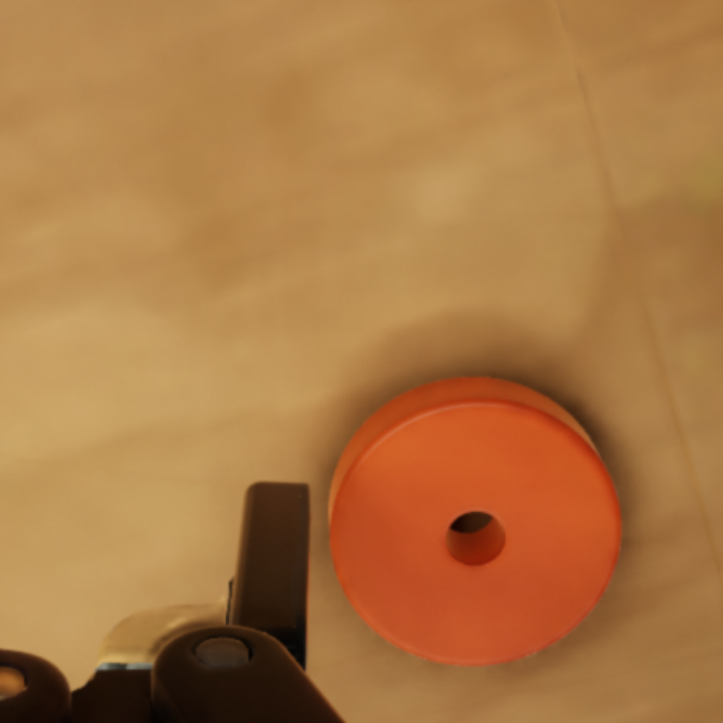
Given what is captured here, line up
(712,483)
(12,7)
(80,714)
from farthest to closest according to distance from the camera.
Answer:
(712,483)
(12,7)
(80,714)

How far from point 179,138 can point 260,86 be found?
1.2 cm

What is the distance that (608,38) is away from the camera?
0.570 ft

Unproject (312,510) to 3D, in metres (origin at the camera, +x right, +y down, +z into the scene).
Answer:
(-0.007, 0.020, 0.191)

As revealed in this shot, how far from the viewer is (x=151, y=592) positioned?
0.636 feet

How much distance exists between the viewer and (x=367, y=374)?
18.6cm

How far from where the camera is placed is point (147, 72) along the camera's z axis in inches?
6.80

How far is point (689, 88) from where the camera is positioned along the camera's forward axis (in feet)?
0.578

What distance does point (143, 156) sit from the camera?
0.176 metres

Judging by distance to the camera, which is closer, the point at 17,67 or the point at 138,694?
the point at 138,694

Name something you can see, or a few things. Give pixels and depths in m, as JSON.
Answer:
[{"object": "orange ring", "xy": [520, 462], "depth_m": 0.179}]

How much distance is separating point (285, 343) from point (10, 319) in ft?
0.117

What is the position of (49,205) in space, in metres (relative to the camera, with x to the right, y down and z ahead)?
(-0.039, -0.020, 0.177)

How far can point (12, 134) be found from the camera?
174mm

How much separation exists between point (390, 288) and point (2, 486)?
0.191ft

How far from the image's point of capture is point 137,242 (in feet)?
0.588

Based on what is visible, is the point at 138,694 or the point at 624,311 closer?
the point at 138,694
